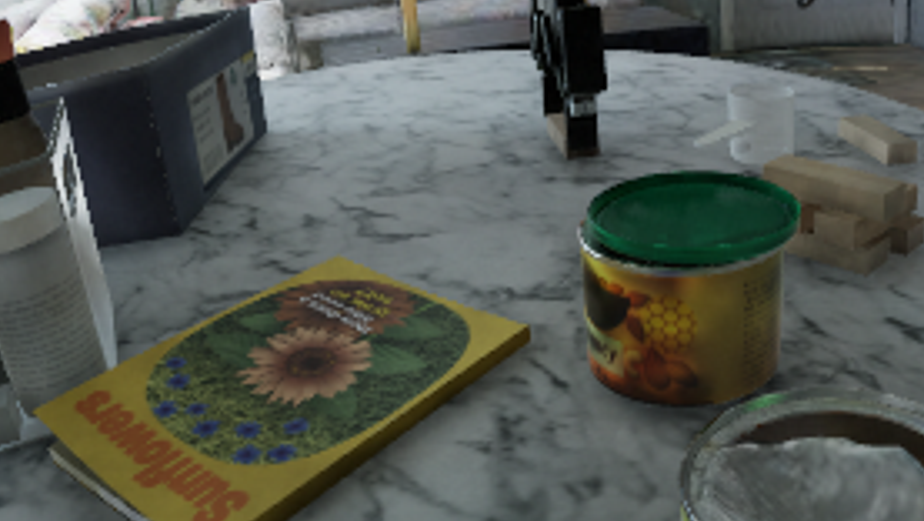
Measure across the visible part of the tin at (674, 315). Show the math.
Real span ≈ 7.9 cm
Edges: (583, 310), (780, 321)
Span in pixels = √((780 − 583)² + (321 − 310)²) = 197 px
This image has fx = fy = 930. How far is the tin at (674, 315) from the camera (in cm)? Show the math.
Distance = focal length × real span ÷ span in pixels = 930 × 7.9 ÷ 197 = 37.3 cm
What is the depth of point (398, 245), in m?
0.539
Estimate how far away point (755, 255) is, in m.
0.344
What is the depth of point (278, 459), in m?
0.338
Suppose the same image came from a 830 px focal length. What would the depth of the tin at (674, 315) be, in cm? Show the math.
Distance = focal length × real span ÷ span in pixels = 830 × 7.9 ÷ 197 = 33.3 cm
